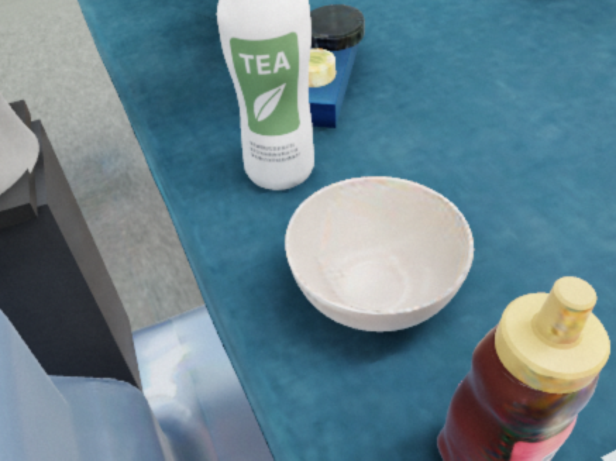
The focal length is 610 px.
Check whether the width of the beige bowl is under 30 cm. Yes or no?
Yes.
Where along the depth axis is the white bottle located at <271, 76>, counting from the camera, in centimetres? Number only.
44.2
Figure out whether the beige bowl or the brown sauce bottle located at <503, 430> is nearer the camera.
brown sauce bottle
